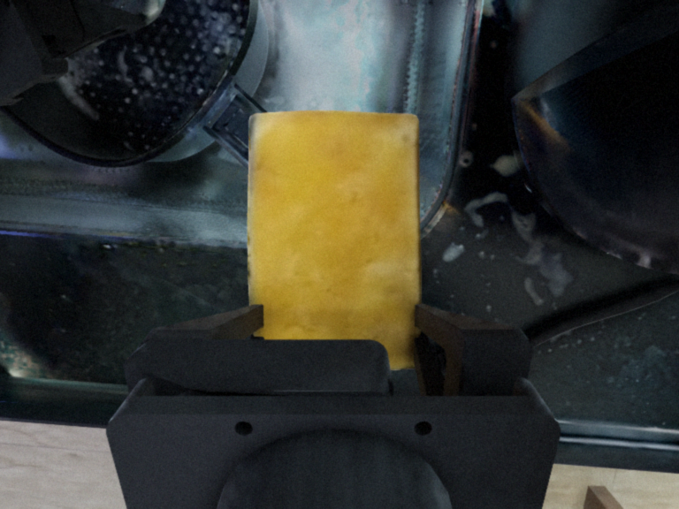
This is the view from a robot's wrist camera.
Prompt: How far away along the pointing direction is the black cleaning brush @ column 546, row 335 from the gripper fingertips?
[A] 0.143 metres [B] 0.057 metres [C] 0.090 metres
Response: B

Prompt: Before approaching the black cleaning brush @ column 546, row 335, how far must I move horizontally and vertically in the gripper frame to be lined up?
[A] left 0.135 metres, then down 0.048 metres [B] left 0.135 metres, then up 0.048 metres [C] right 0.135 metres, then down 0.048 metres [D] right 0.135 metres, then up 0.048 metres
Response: C

